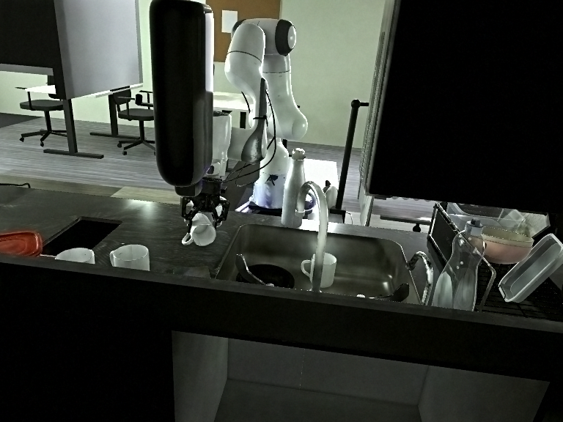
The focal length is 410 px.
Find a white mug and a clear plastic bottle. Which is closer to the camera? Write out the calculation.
White mug: at (204, 234), depth ≈ 121.3 cm
Clear plastic bottle: at (467, 247), depth ≈ 79.7 cm
Depths: 79.7 < 121.3
Closer: clear plastic bottle
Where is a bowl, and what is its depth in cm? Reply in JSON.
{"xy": [509, 236], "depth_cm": 103.8}
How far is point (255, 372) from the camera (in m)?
1.68
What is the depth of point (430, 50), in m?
0.61
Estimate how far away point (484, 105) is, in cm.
63.2
